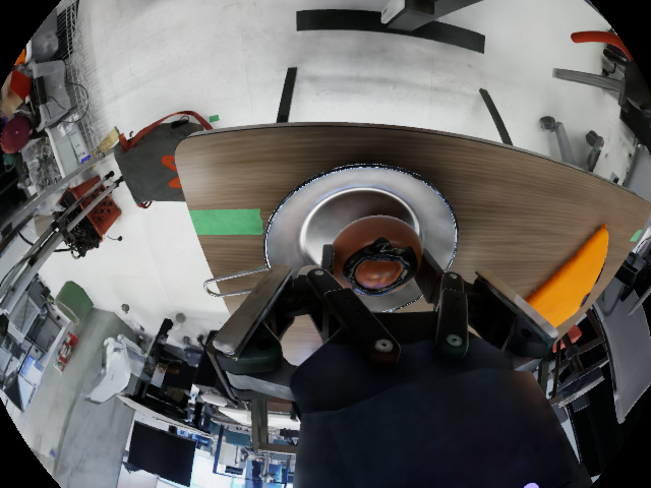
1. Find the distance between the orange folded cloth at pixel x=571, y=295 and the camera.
The camera is separated from the orange folded cloth at pixel x=571, y=295 by 219 mm.
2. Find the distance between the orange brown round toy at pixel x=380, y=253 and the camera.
The camera is separated from the orange brown round toy at pixel x=380, y=253 by 141 mm.
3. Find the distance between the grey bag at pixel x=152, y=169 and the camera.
The camera is separated from the grey bag at pixel x=152, y=169 by 699 mm.
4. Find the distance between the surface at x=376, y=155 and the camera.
The camera is separated from the surface at x=376, y=155 by 145 mm.
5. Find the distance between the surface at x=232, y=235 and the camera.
The camera is separated from the surface at x=232, y=235 by 187 mm.
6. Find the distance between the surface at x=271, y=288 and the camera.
The camera is separated from the surface at x=271, y=288 by 102 mm.
